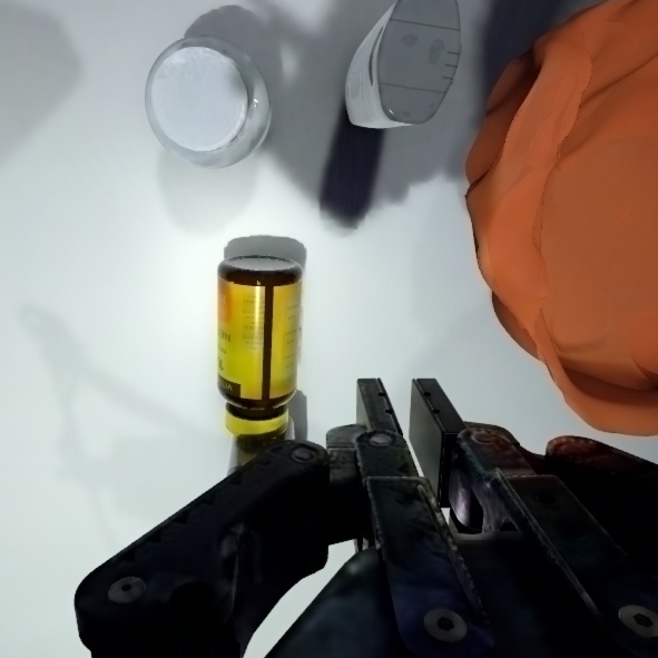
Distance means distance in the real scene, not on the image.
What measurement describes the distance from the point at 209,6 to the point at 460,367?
0.874ft

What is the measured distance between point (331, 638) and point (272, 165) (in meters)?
0.290

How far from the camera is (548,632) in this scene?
0.253 feet

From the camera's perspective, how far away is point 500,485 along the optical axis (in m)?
0.102

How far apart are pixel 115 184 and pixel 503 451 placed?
28.3cm

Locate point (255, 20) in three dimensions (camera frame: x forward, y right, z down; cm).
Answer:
(30.2, -4.1, -16.8)

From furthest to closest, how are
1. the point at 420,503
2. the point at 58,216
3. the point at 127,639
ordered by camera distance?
the point at 58,216 → the point at 420,503 → the point at 127,639

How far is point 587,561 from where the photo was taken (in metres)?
0.082

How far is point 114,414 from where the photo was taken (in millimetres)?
370

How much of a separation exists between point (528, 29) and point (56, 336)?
337 mm

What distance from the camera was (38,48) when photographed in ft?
0.971

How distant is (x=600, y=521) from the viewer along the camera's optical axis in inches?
4.81

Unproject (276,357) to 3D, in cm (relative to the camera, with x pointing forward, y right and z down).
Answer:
(31.6, -3.1, 1.7)

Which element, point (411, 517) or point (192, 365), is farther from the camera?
point (192, 365)

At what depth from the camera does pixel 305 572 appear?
0.391 feet

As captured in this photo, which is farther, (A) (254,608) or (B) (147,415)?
(B) (147,415)

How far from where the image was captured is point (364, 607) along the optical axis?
0.263ft
